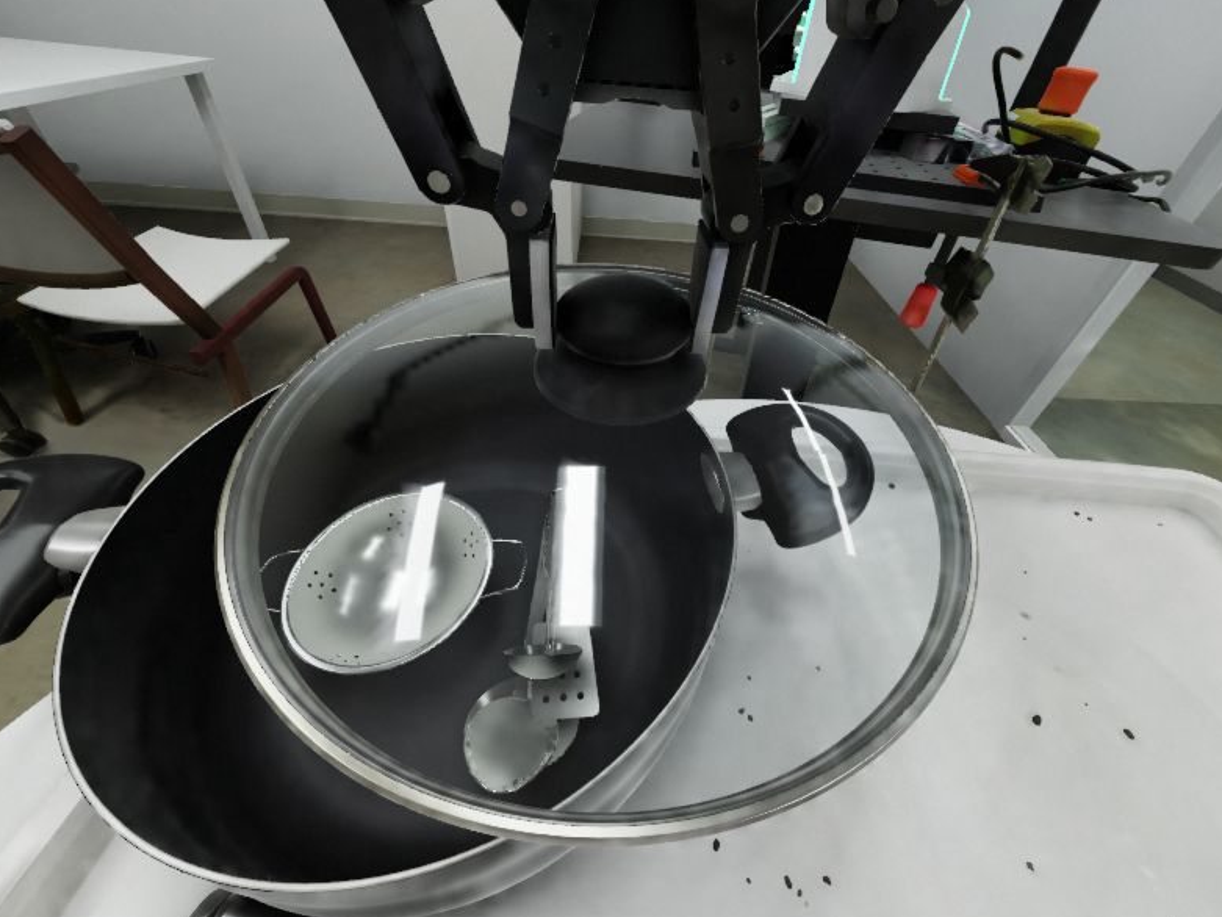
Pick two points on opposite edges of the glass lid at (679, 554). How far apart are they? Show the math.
Actual span ≈ 20.9 cm
Endpoints: (214, 554), (979, 554)
Apparent span = 979 − 214 = 765 px
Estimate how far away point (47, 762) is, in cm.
21.4
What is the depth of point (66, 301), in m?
1.121
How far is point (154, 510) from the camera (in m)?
0.203
